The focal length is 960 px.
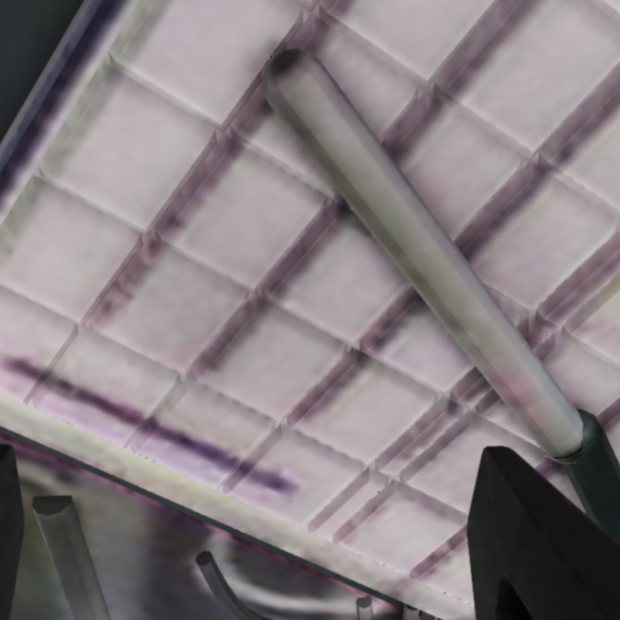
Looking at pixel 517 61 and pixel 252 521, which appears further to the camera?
pixel 252 521

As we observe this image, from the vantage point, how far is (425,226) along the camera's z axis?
5.25 inches

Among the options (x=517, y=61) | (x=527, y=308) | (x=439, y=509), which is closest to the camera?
(x=517, y=61)

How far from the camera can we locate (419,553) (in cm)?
18.7

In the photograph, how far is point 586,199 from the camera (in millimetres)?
142

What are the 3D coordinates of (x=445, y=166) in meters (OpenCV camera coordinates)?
(0.019, -0.020, 0.136)

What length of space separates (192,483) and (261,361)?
0.033 metres

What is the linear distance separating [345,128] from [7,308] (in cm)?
6.1

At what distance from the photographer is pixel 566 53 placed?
127 millimetres

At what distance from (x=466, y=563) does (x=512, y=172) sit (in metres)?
0.086

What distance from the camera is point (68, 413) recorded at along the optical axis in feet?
0.527

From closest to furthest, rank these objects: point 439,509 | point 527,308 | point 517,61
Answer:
1. point 517,61
2. point 527,308
3. point 439,509

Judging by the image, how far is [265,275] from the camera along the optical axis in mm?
146

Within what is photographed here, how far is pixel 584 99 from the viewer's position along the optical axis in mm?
132

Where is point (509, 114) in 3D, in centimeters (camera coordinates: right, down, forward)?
(2.7, -2.6, 13.2)

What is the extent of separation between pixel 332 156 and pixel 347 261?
0.024 metres

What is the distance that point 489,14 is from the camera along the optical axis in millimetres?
125

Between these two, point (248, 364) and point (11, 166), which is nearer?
point (11, 166)

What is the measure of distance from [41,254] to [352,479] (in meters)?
0.069

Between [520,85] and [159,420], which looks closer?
[520,85]

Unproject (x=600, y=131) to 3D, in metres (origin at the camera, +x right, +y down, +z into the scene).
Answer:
(0.039, -0.024, 0.134)

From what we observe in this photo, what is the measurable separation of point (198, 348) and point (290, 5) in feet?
0.187

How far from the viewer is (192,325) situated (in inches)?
5.93
